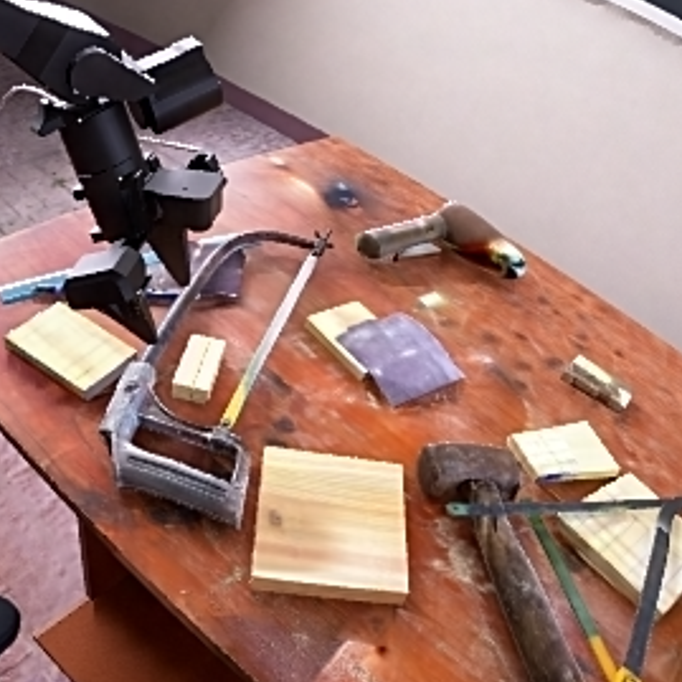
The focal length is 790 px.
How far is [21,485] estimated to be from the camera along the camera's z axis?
1.617 meters

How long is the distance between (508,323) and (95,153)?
0.537 m

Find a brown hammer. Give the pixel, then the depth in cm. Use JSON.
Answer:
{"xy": [442, 472], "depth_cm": 65.8}

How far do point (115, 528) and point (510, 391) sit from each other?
0.443m

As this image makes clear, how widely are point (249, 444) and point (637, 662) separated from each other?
0.379m

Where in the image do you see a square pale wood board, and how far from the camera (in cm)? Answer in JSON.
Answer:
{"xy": [313, 523], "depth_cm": 61.3}

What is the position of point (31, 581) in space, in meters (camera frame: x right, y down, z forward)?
(-0.630, 0.452, 1.439)

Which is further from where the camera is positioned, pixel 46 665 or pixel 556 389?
pixel 46 665

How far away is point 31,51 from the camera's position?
50.5cm

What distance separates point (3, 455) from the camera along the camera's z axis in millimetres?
1670

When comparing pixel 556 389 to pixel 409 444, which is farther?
pixel 556 389

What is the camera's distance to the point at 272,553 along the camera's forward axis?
1.910 ft

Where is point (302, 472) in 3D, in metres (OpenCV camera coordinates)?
(-0.032, 0.110, 0.653)

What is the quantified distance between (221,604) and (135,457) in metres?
0.142

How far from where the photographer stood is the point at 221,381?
74.9 cm

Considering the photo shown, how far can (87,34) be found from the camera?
51.7 cm

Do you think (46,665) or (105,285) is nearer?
(105,285)

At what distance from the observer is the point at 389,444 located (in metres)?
0.728

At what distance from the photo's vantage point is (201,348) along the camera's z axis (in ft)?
2.467
